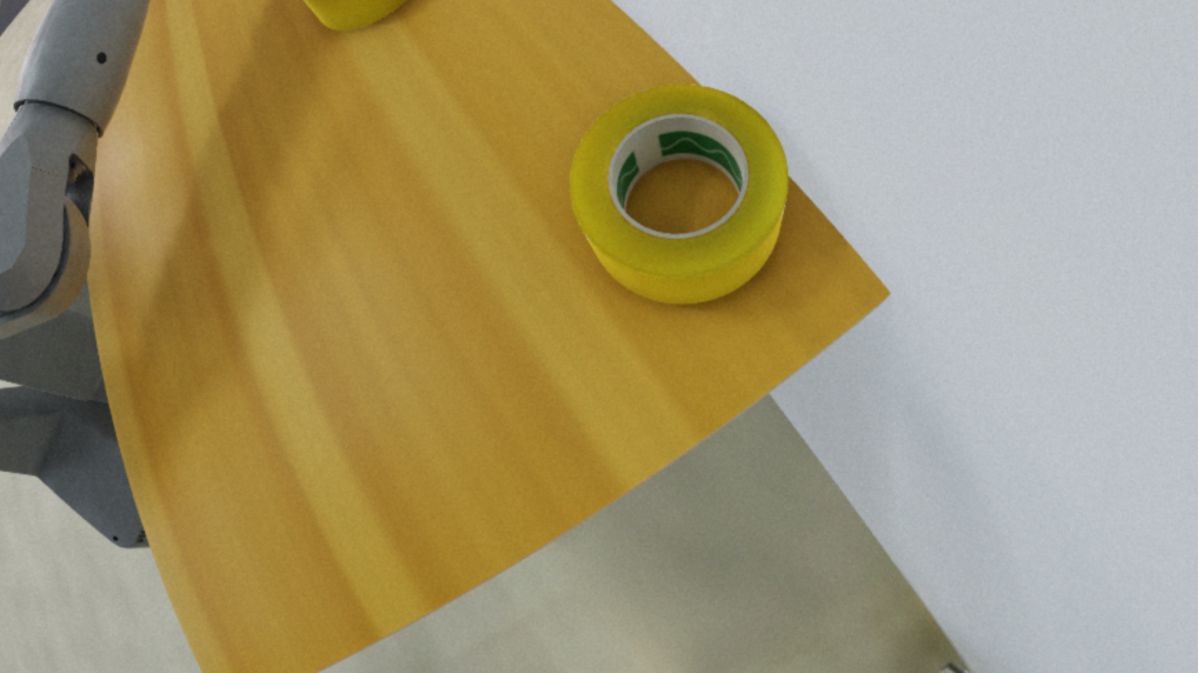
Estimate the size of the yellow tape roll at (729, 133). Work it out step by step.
True size ≈ 13.6 cm
Edges: (679, 84), (679, 303)
Size in the image = 303 − 84 = 219 px
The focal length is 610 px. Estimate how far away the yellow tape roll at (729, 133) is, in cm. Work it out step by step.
Depth = focal length × true size / size in the image = 610 × 13.6 / 219 = 37.9 cm
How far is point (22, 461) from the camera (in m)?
0.709
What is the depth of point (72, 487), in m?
0.771
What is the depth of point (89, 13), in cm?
34.7
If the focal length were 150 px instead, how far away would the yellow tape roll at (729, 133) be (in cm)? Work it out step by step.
Depth = focal length × true size / size in the image = 150 × 13.6 / 219 = 9.3 cm
